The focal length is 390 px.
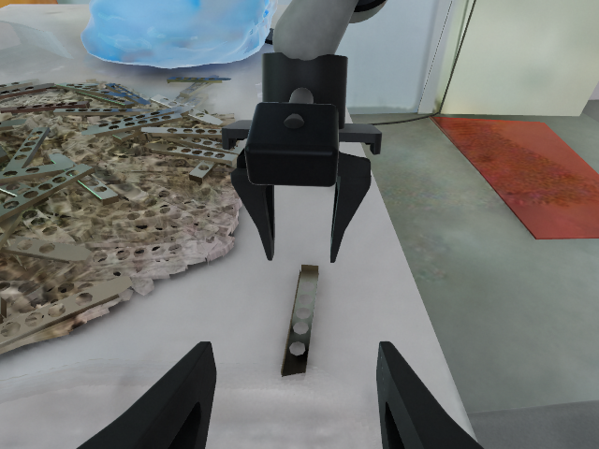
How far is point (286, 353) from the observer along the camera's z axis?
0.29m

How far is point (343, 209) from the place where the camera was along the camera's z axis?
0.869 feet

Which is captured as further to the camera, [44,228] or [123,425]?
[44,228]

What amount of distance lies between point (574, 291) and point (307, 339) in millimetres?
1414

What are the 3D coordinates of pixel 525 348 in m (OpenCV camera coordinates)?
(0.690, 0.378, 1.161)

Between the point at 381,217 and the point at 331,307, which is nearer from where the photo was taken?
the point at 331,307

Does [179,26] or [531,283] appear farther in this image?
[531,283]

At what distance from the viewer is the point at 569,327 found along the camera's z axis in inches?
47.78

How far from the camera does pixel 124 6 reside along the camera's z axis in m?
0.67

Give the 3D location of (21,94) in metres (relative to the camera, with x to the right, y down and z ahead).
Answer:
(-0.439, -0.205, 0.645)

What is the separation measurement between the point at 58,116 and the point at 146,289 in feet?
1.17

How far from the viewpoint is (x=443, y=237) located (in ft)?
5.11

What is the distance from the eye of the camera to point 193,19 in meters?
0.66

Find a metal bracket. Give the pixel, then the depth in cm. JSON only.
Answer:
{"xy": [300, 364], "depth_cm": 28.2}

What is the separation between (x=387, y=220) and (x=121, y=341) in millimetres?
271

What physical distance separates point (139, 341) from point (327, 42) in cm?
25.2

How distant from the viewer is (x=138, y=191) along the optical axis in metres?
0.42

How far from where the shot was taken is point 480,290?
1.34 m
